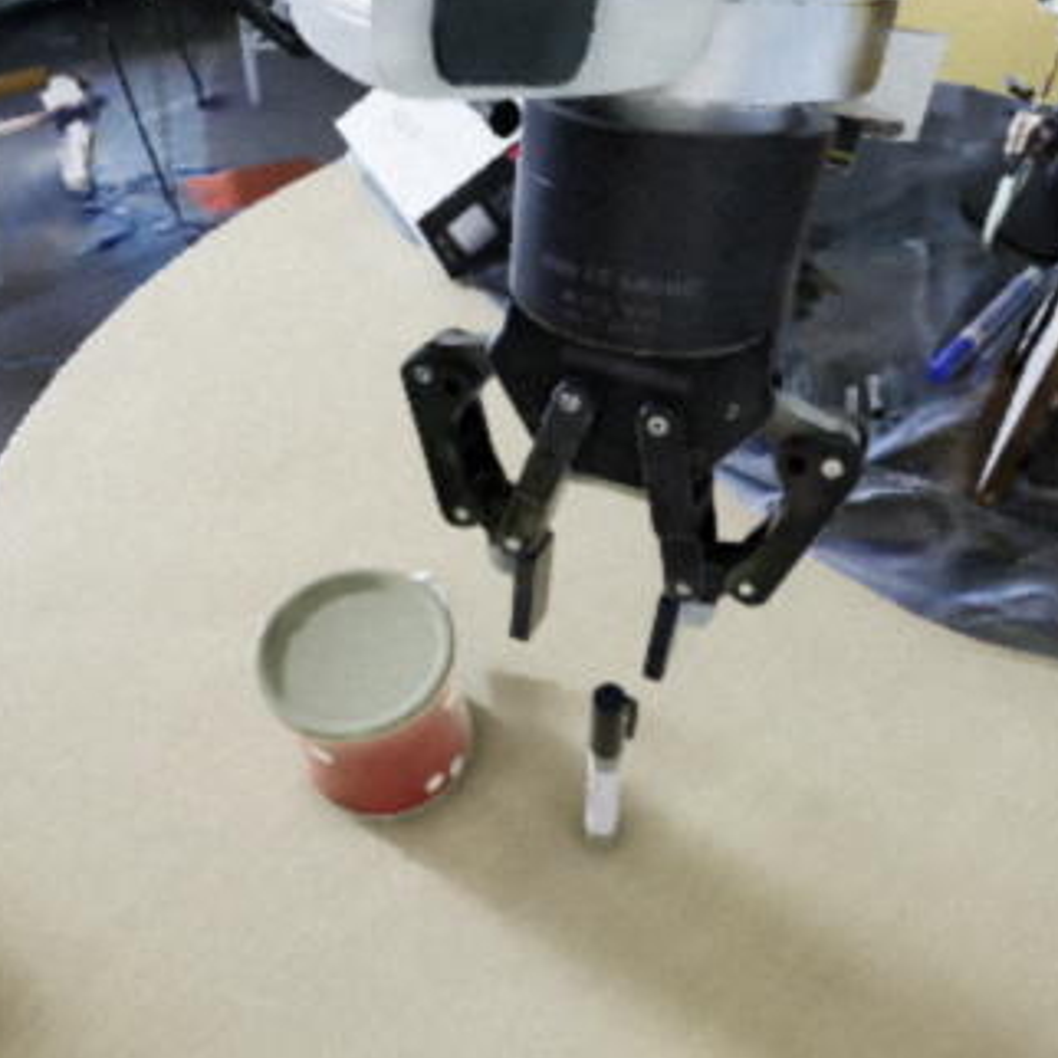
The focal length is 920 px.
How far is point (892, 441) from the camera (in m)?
0.585
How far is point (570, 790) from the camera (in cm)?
48.0
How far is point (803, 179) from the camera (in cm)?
21.1
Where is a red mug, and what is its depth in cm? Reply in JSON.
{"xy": [366, 740], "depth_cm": 40.4}
